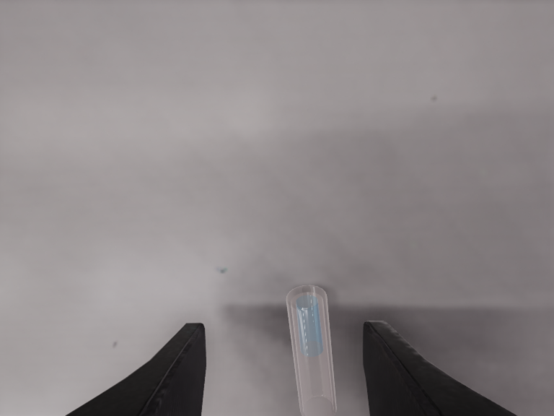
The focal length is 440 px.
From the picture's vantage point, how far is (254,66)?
0.334 ft

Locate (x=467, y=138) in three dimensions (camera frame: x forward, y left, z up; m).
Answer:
(0.106, -0.045, 0.017)

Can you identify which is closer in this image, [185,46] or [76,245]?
[185,46]

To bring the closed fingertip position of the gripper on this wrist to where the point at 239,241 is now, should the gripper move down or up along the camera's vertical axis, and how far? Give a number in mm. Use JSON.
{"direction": "up", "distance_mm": 35}

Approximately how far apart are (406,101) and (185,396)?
8.1 centimetres

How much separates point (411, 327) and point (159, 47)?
3.93 inches

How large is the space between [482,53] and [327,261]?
0.062 meters

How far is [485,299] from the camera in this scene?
12.3 centimetres

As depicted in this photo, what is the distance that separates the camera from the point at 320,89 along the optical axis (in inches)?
4.06

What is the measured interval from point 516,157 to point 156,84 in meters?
0.088

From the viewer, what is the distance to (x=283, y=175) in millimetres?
112

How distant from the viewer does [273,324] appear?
0.130m

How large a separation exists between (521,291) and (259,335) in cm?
7.4

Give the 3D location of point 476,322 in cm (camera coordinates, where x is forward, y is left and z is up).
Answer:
(12.6, -5.7, -3.2)

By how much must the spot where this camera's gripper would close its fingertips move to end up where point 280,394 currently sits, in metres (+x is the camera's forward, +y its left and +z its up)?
(0.023, 0.001, -0.015)

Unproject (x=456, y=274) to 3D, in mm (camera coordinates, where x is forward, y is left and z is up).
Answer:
(120, -48, -18)

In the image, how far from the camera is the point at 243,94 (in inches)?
4.11

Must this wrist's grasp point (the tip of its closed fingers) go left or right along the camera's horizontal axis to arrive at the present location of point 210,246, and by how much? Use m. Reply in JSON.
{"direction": "left", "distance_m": 0.020}

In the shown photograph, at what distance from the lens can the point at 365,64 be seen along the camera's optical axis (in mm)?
101

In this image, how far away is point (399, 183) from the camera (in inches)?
4.37

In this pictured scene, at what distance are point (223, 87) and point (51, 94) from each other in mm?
42

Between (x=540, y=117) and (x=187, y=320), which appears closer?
(x=540, y=117)

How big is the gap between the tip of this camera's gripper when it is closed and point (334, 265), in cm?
3.2

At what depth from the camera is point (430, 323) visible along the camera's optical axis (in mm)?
127
